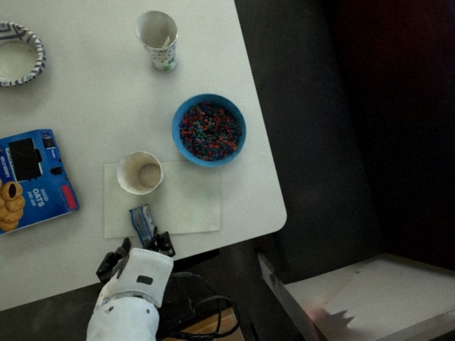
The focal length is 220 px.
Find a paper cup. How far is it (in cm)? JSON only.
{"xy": [138, 175], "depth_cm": 53.2}
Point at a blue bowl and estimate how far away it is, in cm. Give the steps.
Position in the image: (231, 106)
Endpoints: (182, 103), (235, 156)
Apparent size = √((235 − 182)² + (156 − 103)²) = 75 px
Physical size ≈ 17.8 cm
Distance from the camera = focal length × physical size / apparent size = 220 × 17.8 / 75 = 52.2 cm
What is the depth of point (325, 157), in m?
0.882
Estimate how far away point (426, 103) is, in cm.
65.3
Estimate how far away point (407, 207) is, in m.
0.771
